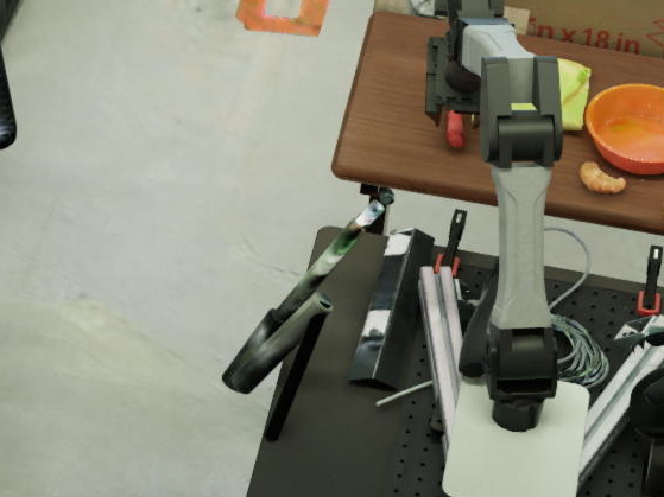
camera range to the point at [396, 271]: 4.20m
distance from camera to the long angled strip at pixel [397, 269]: 4.20m
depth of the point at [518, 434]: 3.94m
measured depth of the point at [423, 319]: 4.13m
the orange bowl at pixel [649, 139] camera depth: 4.40m
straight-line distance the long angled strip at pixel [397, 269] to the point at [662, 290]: 0.35m
